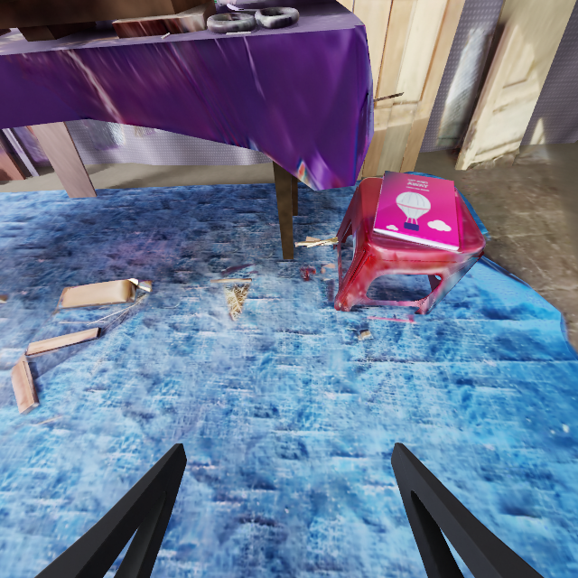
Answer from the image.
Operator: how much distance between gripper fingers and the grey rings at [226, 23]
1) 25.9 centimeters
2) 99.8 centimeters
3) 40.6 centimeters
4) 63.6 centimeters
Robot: 3) 40.6 centimeters
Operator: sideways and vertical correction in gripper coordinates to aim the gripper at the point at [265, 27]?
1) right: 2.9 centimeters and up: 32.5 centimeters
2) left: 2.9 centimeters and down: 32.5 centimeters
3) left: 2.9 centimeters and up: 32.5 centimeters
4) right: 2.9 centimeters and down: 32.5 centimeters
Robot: 3) left: 2.9 centimeters and up: 32.5 centimeters
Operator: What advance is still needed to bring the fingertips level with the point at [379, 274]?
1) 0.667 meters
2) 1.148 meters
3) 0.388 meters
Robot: 3) 0.388 meters
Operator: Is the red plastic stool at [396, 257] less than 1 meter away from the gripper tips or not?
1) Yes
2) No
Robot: 1) Yes
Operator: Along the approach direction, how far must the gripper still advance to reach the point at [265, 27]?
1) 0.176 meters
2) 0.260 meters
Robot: 2) 0.260 meters
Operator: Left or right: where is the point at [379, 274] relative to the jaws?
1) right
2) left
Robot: 1) right
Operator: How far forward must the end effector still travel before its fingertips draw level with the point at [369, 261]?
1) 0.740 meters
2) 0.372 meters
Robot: 2) 0.372 meters
